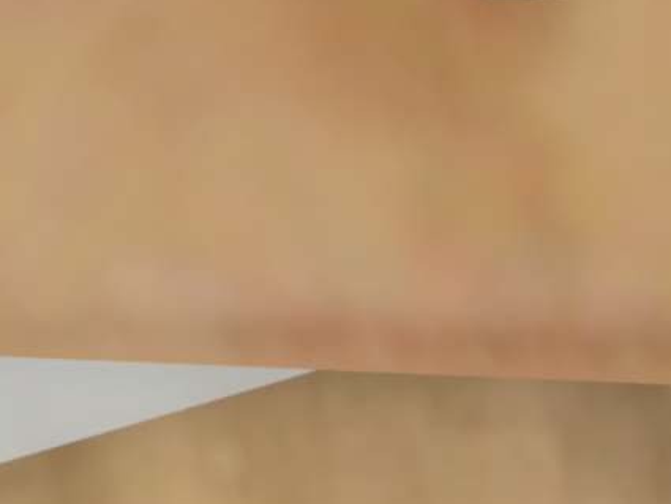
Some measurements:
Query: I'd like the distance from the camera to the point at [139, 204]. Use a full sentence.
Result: In camera coordinates, the point at [139, 204] has a depth of 8.4 centimeters.
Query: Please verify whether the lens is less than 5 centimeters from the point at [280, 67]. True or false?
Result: False.
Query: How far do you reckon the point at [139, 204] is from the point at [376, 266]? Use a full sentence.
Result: The direct distance between the point at [139, 204] and the point at [376, 266] works out to 2.0 centimeters.
